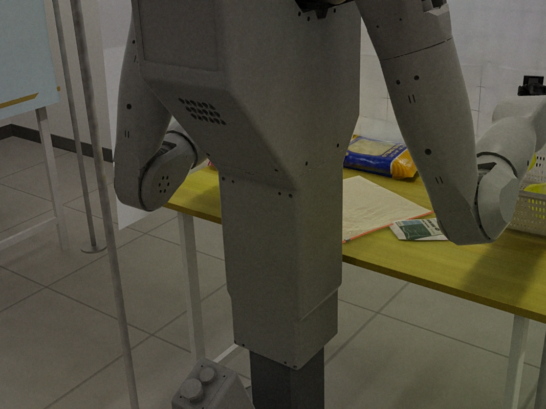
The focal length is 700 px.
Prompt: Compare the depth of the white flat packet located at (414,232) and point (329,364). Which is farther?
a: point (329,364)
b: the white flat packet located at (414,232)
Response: a

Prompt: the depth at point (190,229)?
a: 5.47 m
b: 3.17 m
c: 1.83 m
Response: c

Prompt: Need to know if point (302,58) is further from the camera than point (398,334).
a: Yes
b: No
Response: b

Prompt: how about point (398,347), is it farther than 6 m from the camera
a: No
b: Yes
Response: a

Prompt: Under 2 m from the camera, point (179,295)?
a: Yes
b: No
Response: b

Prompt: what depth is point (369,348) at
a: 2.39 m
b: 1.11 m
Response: a

